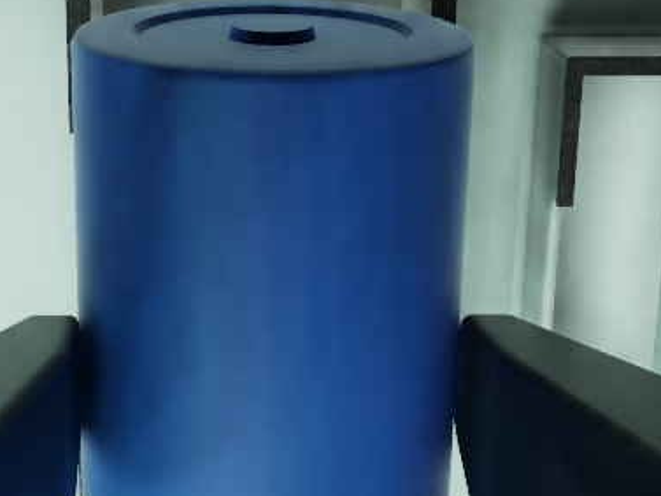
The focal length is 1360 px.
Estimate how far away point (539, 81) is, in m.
0.156
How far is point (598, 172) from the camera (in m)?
0.161
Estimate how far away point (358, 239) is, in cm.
9.9
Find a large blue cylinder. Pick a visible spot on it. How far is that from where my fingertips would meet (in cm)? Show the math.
Where the fingertips would meet: pixel (256, 378), depth ≈ 11.5 cm
Large blue cylinder: pixel (337, 360), depth ≈ 10.1 cm
Ahead = object depth − fingertip depth = 10.1 − 11.5 = -1.4 cm
Right of the fingertips ≈ 0.5 cm
Down from the fingertips ≈ -0.4 cm
Distance = √(ahead² + right² + down²) = √((-1.4)² + 0.5² + (-0.4)²) = 1.5 cm
